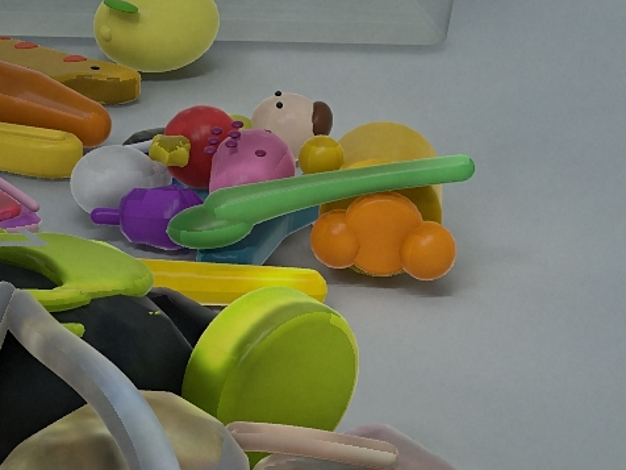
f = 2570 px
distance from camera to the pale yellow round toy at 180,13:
1.059 m.
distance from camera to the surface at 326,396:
0.689 m.
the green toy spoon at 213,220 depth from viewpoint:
0.850 m.
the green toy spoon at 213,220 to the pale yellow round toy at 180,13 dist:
0.227 m.
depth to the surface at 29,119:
0.957 m.
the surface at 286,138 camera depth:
0.968 m.
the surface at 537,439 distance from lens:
0.761 m.
